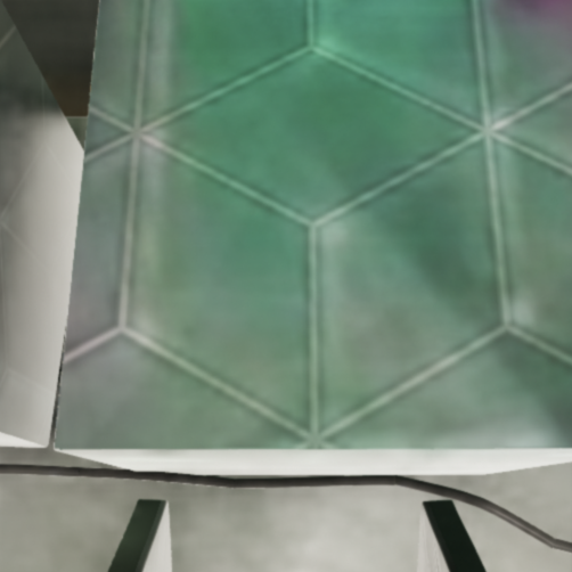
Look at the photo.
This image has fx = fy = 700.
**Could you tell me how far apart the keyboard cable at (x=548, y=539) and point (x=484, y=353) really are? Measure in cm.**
7.9 cm.

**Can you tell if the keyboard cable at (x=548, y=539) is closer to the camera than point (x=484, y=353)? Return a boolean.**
False

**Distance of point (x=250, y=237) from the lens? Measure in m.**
0.142 m.

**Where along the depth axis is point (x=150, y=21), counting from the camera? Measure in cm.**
15.8 cm.

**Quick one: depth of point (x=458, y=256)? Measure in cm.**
14.0 cm.

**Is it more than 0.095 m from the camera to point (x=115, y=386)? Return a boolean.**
True

